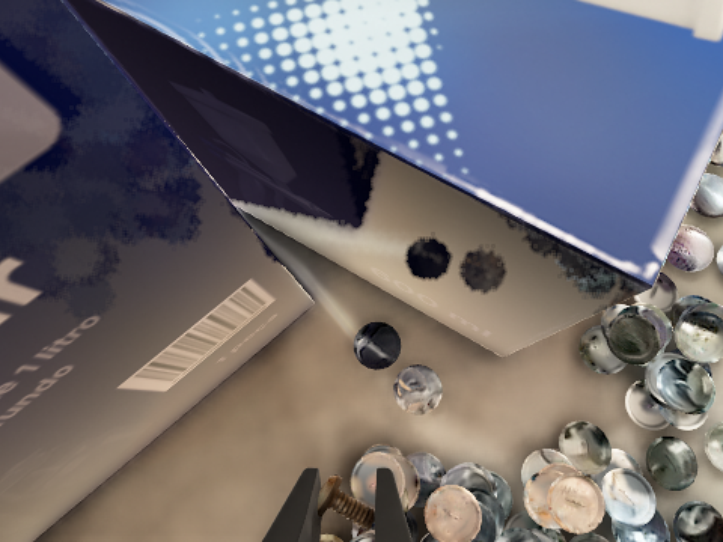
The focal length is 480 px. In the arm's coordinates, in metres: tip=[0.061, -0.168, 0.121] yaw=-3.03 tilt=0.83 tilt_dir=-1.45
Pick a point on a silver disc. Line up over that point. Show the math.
Silver disc: pixel (722, 446)
Spot straight below the gripper: (367, 454)
Gap right in the image ~ 0.143 m
Gap up in the image ~ 0.001 m
Image right, in the arm's axes = (cos(yaw), sin(yaw)) = (cos(-3.03), sin(-3.03)) = (-0.994, -0.111)
Image up, in the arm's axes = (-sin(yaw), cos(yaw)) = (0.111, -0.994)
Move = gap right * image right + gap up * image up = 0.143 * (-0.994, -0.111) + 0.001 * (0.111, -0.994) = (-0.142, -0.017) m
New position = tip + move = (0.061, -0.168) + (-0.142, -0.017) = (-0.081, -0.185) m
Length of the move = sqrt((-0.142)**2 + (-0.017)**2) = 0.143 m
Lined up before moving (within 0.02 m)? 0.143 >= 0.02, so no
